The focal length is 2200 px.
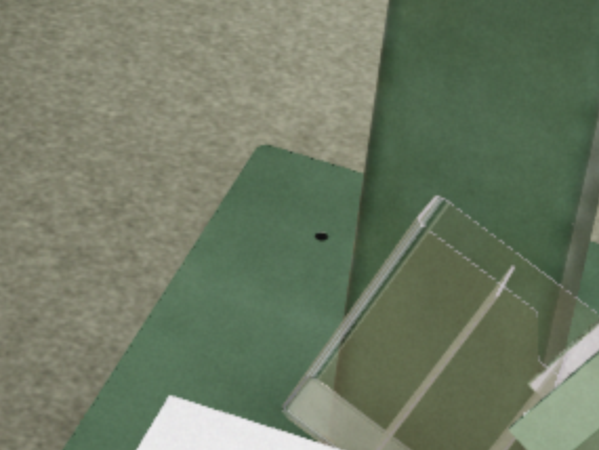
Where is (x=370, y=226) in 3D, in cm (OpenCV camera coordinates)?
(4.8, 0.1, 147.7)

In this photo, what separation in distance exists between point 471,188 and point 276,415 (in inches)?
15.13

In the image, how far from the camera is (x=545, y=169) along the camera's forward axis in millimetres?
1398

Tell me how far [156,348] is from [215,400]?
7.5cm

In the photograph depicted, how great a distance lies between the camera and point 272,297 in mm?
1850

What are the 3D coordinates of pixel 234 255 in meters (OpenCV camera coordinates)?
(-0.056, 0.026, 1.886)

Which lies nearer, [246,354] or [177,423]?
[177,423]

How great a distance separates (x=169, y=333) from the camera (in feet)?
5.923

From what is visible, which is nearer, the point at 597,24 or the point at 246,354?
the point at 597,24

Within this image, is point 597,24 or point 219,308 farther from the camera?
point 219,308

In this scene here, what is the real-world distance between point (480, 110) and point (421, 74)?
0.143 feet

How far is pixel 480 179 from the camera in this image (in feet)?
4.662

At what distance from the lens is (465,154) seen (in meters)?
1.413

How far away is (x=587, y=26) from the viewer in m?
1.323

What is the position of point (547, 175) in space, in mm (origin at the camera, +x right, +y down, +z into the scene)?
(158, -31, 1400)

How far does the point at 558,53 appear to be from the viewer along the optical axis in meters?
1.342

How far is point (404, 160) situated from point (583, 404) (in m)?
0.573

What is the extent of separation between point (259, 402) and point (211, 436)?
17.59 inches

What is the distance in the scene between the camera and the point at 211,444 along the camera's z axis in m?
1.302

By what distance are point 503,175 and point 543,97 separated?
70 millimetres

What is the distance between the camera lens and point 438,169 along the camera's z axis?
4.684 ft
